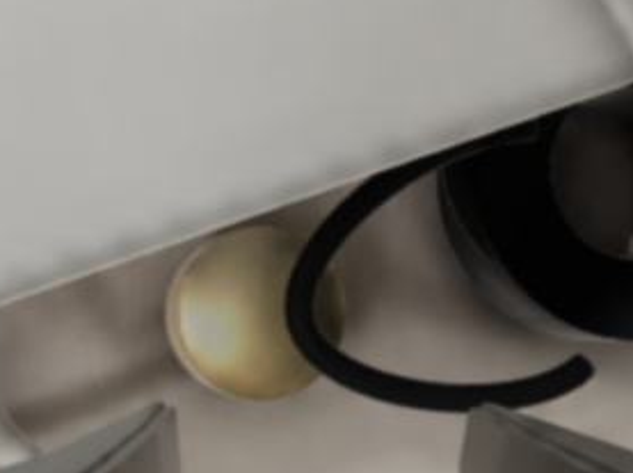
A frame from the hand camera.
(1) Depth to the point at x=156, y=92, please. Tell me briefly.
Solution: 140 mm.
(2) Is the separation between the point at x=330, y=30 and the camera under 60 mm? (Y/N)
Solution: N
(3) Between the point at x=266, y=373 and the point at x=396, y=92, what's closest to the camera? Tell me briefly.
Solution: Should be the point at x=396, y=92.
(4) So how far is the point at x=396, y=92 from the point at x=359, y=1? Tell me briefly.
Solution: Just about 13 mm.
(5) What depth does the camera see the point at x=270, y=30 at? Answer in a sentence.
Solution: The depth is 145 mm.
